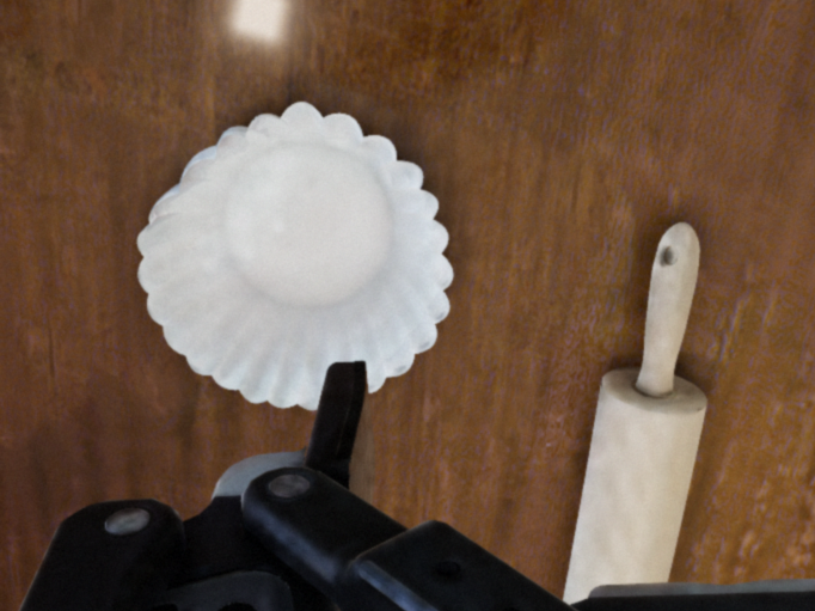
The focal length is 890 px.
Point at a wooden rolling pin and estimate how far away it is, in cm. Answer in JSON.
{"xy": [648, 462], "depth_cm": 46.6}
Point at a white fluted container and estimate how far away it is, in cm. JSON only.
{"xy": [243, 228], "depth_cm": 47.0}
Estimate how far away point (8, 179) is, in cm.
45.5
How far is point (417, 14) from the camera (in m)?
0.436
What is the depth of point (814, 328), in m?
0.507
